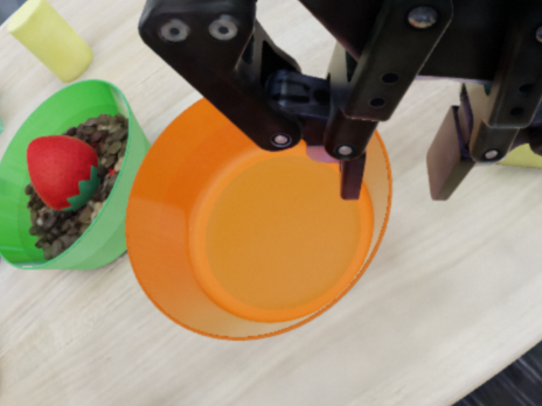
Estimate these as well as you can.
Find the difference in distance from the camera, the yellow cylinder block @ (x=44, y=39) versus the point at (x=536, y=291). A rough figure will do.
=> 12 cm
Find the distance between the green bowl @ (x=6, y=215) and the camera. A rough figure will do.
=> 24 cm
Which would the camera see as farther away: the point at (x=6, y=400) or the point at (x=395, y=316)?
=> The point at (x=6, y=400)
Tell me the distance from the viewpoint to the point at (x=15, y=380). A rough figure will do.
=> 24 cm
For the log: distance between the green bowl @ (x=6, y=215) and the yellow cylinder block @ (x=44, y=39)? A rough figure will do.
=> 14 cm
Compute the norm of the vector from the point at (x=58, y=307) to the point at (x=536, y=291). A rough figure will do.
=> 27 cm
